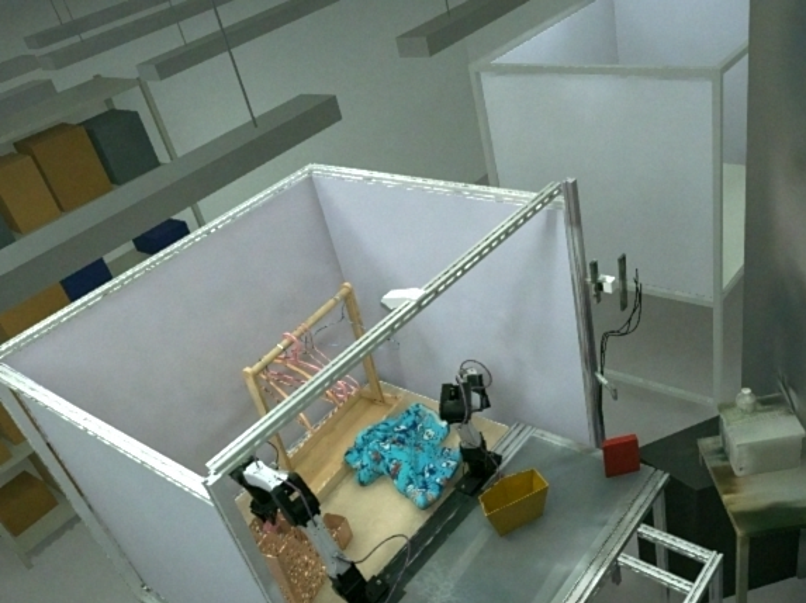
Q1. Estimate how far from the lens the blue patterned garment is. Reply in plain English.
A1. The blue patterned garment sits about 9.5 ft away.

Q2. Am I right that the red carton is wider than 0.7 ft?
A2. nope

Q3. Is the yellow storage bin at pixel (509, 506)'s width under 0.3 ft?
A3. nope

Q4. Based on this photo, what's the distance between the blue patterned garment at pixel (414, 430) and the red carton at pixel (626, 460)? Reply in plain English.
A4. About 2.6 ft.

